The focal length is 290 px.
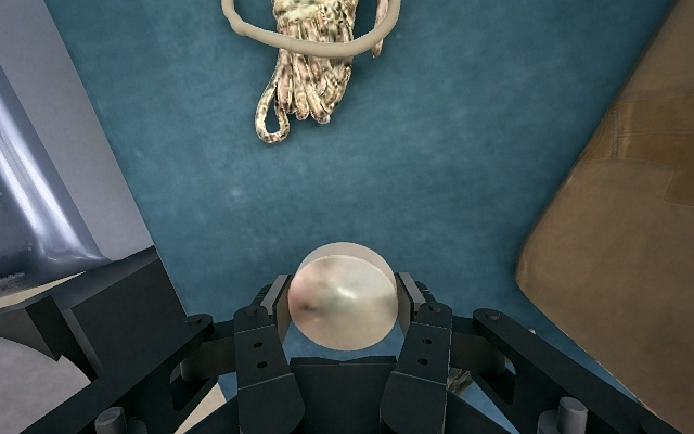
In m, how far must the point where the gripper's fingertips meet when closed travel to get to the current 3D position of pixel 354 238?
0.06

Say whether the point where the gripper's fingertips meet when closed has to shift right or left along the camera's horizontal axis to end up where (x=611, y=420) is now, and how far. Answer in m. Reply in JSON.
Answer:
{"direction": "right", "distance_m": 0.057}

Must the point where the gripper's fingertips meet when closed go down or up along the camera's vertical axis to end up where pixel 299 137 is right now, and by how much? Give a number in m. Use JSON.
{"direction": "up", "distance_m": 0.093}

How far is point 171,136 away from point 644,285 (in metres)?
0.27

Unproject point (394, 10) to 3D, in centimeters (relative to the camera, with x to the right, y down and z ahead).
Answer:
(2.4, -10.3, 14.3)

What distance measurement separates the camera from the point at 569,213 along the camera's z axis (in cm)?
17.0

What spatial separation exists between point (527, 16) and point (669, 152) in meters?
0.10

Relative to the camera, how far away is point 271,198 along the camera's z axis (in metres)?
0.20

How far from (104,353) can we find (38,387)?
0.04 metres

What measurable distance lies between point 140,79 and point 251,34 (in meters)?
0.09

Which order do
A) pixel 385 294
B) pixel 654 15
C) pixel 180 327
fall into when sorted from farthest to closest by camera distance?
pixel 654 15 > pixel 385 294 > pixel 180 327

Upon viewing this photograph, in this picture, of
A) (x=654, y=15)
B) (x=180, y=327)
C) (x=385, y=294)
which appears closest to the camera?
(x=180, y=327)

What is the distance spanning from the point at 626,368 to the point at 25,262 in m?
0.42

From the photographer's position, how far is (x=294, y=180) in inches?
7.73

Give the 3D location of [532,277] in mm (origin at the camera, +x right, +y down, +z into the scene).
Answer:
(116, 38, 179)

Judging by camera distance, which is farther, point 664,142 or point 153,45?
point 153,45

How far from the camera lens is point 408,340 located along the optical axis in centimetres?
8.1

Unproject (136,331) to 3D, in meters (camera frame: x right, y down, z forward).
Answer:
(-0.209, 0.113, 0.283)

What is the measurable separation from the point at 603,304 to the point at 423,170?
11.4cm

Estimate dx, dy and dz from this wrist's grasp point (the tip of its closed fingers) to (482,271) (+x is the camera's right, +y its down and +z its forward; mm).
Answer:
(99, -1, 56)

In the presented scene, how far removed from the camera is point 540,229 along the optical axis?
0.610ft

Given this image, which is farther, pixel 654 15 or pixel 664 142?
pixel 654 15

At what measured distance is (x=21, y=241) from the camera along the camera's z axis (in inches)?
9.79

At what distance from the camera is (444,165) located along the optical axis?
18.9 centimetres

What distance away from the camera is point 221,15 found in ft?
0.57

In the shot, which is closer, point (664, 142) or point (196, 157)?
point (664, 142)

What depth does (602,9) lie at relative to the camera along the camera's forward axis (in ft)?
0.54
